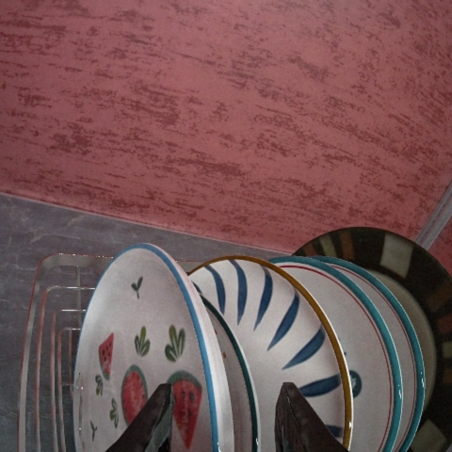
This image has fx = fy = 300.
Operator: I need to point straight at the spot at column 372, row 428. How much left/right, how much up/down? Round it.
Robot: right: 0.09 meters, down: 0.07 meters
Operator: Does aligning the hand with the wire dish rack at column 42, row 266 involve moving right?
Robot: no
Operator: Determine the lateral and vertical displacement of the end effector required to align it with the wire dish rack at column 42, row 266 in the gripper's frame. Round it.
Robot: left: 0.15 meters, down: 0.02 meters
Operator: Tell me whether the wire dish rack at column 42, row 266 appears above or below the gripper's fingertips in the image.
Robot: above
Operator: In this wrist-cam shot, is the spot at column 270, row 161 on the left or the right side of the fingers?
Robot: right
